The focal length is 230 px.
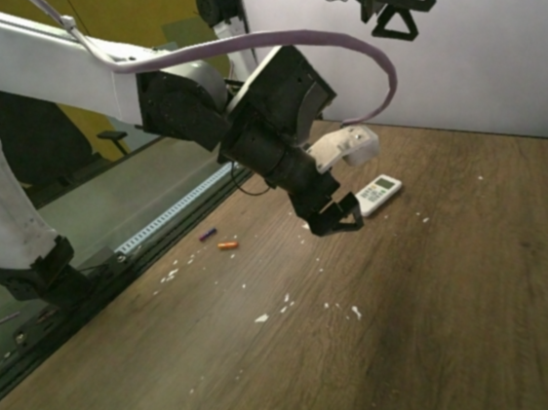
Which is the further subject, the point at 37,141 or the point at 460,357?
the point at 37,141

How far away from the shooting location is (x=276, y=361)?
0.325 m

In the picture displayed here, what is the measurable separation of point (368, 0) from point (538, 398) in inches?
21.78

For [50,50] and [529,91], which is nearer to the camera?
[50,50]

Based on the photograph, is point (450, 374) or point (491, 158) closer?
point (450, 374)

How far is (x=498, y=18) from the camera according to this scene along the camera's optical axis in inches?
18.85

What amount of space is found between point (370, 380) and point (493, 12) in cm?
79.2

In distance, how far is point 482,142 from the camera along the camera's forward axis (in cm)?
54.9

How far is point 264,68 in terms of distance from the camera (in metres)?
0.193

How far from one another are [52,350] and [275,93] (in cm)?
57.1

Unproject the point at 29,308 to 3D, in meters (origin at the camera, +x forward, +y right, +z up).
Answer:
(0.488, -0.480, -0.204)

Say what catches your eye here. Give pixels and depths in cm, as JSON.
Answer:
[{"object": "white remote control", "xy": [379, 189], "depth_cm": 49.5}]

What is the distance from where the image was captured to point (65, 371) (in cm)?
39.5

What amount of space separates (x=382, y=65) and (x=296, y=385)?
1.208ft

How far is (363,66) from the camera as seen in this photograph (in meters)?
0.715

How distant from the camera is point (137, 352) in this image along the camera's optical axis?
1.273 ft

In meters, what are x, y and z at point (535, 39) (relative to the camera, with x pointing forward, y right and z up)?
(0.464, 0.593, 0.375)

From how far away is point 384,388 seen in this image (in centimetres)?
27.4
